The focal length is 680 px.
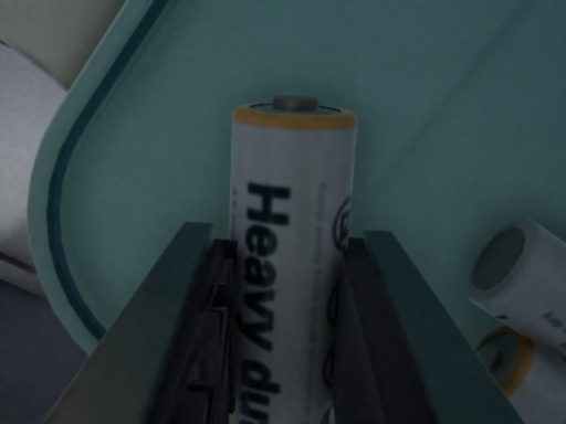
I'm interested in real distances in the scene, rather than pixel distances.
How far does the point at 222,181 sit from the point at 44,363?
467 mm

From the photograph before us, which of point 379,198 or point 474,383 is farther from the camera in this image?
point 379,198

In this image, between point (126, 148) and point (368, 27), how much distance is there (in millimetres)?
38

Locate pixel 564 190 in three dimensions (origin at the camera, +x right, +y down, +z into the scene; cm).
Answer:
(4.1, -0.3, 10.0)

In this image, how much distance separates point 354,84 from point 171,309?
0.159 feet

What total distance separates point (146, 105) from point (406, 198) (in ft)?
0.131

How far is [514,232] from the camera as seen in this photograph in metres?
0.095

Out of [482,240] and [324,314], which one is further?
[482,240]

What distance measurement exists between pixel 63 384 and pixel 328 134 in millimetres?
485

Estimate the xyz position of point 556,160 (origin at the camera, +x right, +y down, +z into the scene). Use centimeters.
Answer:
(4.0, -0.7, 9.8)

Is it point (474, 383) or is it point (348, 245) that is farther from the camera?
point (348, 245)

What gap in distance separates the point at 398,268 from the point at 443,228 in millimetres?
32

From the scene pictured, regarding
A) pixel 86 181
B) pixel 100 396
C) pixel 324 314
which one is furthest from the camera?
pixel 86 181

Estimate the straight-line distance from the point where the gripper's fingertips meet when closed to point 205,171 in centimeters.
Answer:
2.4

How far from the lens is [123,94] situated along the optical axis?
9.4cm

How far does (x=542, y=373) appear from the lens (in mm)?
93

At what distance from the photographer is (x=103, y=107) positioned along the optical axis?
93mm

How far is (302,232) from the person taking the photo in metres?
0.073

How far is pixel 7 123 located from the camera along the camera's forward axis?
0.568 m

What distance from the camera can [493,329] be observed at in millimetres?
106

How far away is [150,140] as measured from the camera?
9.7cm

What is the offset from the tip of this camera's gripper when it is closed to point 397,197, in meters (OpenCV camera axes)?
(0.017, -0.014, 0.013)

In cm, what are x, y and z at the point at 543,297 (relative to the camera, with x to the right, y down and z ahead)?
(3.4, 1.1, 8.9)

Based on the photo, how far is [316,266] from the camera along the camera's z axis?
2.96 inches

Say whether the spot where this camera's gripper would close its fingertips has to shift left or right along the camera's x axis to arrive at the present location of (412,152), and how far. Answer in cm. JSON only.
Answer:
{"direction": "right", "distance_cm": 1.9}

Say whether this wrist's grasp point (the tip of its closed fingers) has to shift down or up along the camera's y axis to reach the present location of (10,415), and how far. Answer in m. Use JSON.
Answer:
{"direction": "down", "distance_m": 0.123}

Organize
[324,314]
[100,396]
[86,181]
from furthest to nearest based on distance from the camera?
1. [86,181]
2. [324,314]
3. [100,396]
